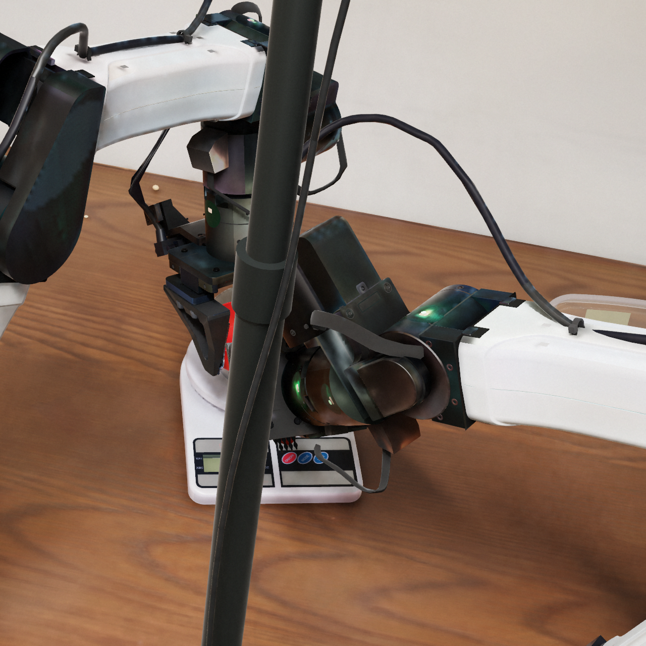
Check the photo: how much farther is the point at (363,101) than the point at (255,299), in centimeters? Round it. ~81 cm
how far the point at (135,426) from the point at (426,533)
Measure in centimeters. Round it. ~28 cm
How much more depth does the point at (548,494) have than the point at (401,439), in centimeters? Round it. ~38 cm
